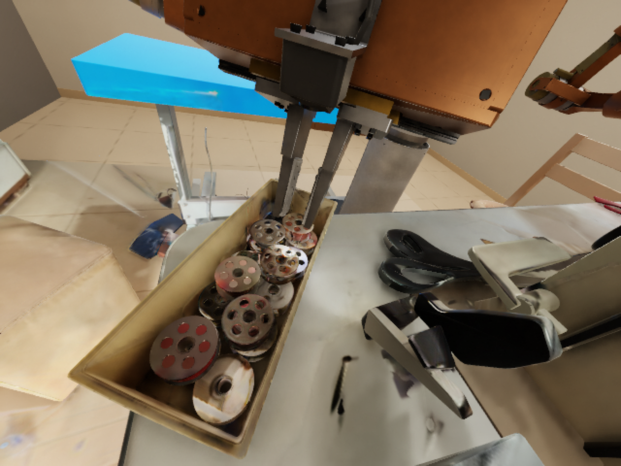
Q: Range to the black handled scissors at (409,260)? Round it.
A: about 7 inches
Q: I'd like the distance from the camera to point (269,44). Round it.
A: about 4 inches
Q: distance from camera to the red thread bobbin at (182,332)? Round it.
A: about 4 inches
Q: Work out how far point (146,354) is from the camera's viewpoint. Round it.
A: about 4 inches
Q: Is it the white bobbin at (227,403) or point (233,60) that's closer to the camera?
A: the white bobbin at (227,403)
